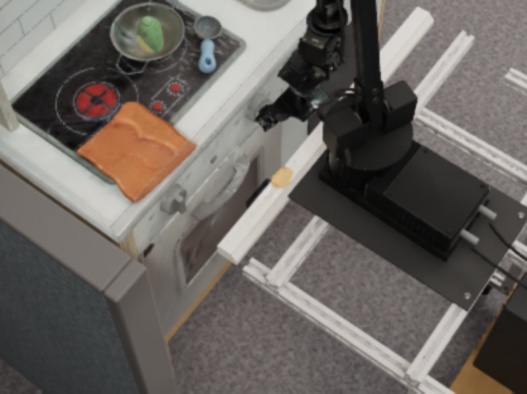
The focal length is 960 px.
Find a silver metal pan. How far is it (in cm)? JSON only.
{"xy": [131, 48], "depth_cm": 130.1}
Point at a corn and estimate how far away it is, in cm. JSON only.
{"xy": [145, 33], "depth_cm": 126.8}
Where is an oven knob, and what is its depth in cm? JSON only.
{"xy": [178, 195], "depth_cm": 123.7}
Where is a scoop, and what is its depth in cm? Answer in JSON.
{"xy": [208, 24], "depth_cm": 131.9}
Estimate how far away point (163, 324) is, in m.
1.50
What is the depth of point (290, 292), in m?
1.15
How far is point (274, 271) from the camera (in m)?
1.13
